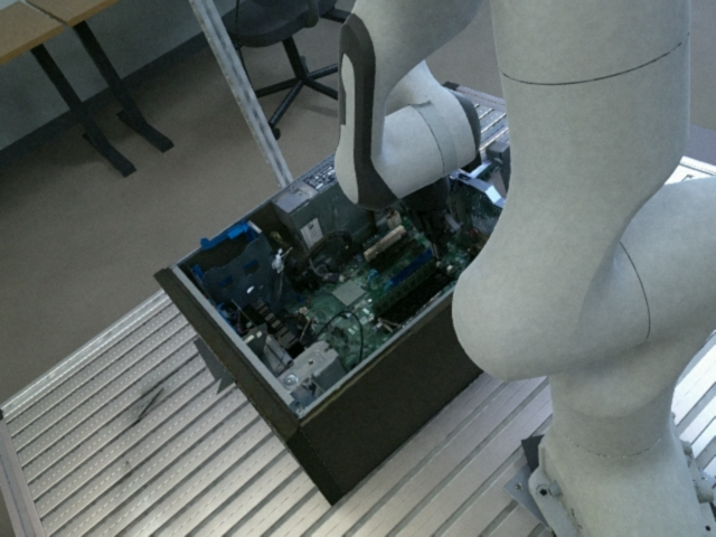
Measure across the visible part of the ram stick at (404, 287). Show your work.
True size ~ 13.3 cm
Endpoints: (373, 312), (436, 263)
Apparent size = sqrt((436 - 373)**2 + (312 - 263)**2) = 80 px
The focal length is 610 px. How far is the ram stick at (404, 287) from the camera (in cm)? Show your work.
Distance = focal length * true size / apparent size = 610 * 13.3 / 80 = 101.4 cm
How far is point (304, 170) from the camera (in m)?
2.576
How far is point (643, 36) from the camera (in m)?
0.322
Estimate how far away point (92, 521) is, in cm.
88.6
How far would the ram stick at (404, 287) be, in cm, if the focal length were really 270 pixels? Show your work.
Distance = focal length * true size / apparent size = 270 * 13.3 / 80 = 44.9 cm
